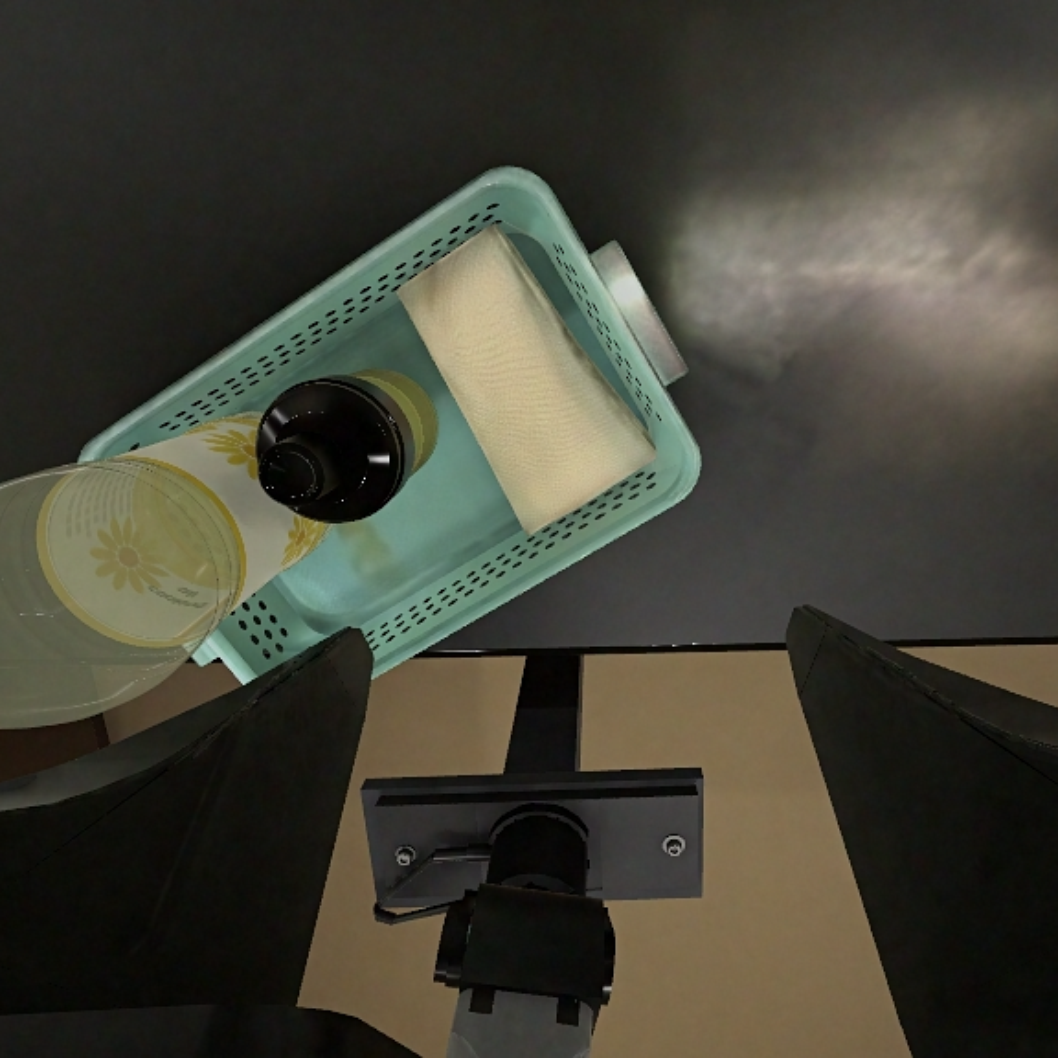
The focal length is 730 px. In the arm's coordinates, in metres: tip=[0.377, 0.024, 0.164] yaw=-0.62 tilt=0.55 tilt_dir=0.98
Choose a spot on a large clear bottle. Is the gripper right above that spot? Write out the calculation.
Large clear bottle: at (24, 590)
Going straight down, the gripper lands at: (589, 422)
Offset right in the image ~ -0.162 m
Offset up in the image ~ -0.015 m
Image right, in the arm's axes = (cos(yaw), sin(yaw)) = (cos(-0.62), sin(-0.62)) = (0.814, -0.581)
Image up, in the arm's axes = (-sin(yaw), cos(yaw)) = (0.581, 0.814)
Move = offset right * image right + offset up * image up = -0.162 * (0.814, -0.581) + (-0.015) * (0.581, 0.814) = (-0.141, 0.082) m
New position = tip + move = (0.377, 0.024) + (-0.141, 0.082) = (0.236, 0.106) m
Distance to move = sqrt((-0.141)**2 + 0.082**2) = 0.163 m
Lined up (within 0.02 m)? 0.163 >= 0.02, so no
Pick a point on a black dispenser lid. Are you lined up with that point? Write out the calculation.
Black dispenser lid: at (349, 450)
Going straight down, the gripper lands at: (589, 422)
Offset right in the image ~ -0.101 m
Offset up in the image ~ 0.003 m
Image right, in the arm's axes = (cos(yaw), sin(yaw)) = (cos(-0.62), sin(-0.62)) = (0.814, -0.581)
Image up, in the arm's axes = (-sin(yaw), cos(yaw)) = (0.581, 0.814)
Move = offset right * image right + offset up * image up = -0.101 * (0.814, -0.581) + 0.003 * (0.581, 0.814) = (-0.080, 0.061) m
New position = tip + move = (0.377, 0.024) + (-0.080, 0.061) = (0.297, 0.085) m
Distance to move = sqrt((-0.080)**2 + 0.061**2) = 0.101 m
Lined up (within 0.02 m)? 0.101 >= 0.02, so no
